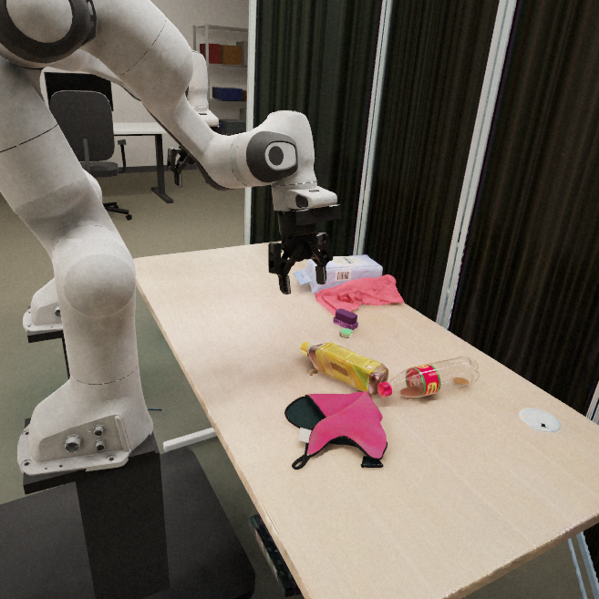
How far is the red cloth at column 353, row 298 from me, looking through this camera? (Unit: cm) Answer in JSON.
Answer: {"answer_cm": 144}
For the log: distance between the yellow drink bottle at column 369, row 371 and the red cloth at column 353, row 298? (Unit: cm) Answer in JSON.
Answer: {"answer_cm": 43}
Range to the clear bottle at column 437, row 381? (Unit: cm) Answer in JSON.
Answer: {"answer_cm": 104}
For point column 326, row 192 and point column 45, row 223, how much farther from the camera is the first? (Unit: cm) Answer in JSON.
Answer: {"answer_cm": 19}
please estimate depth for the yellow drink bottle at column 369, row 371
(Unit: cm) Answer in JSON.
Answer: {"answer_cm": 104}
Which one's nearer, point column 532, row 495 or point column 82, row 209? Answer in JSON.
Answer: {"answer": "point column 82, row 209"}
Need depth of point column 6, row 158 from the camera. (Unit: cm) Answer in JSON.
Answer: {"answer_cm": 60}
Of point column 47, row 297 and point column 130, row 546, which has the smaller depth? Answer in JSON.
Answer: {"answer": "point column 130, row 546"}
